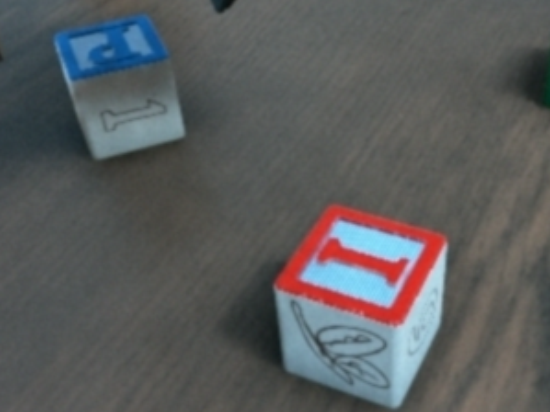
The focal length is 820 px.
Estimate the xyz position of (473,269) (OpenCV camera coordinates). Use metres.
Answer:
(0.054, 0.017, 0.220)

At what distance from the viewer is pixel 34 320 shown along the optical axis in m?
0.219

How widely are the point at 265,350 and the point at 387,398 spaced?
35mm

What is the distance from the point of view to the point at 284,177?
0.844 feet

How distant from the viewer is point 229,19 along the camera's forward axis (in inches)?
13.28

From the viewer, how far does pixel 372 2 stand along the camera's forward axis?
0.340m

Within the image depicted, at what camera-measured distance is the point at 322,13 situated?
0.336 meters

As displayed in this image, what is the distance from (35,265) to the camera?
235mm

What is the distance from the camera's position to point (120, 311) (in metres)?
0.219

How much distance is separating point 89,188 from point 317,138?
0.074 metres

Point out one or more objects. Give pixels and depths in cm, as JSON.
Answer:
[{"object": "blue block", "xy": [103, 63], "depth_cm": 25.7}]

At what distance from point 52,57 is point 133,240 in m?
0.114

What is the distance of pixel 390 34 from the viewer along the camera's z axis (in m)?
0.320

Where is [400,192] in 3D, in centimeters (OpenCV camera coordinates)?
(3.8, -0.4, 24.8)
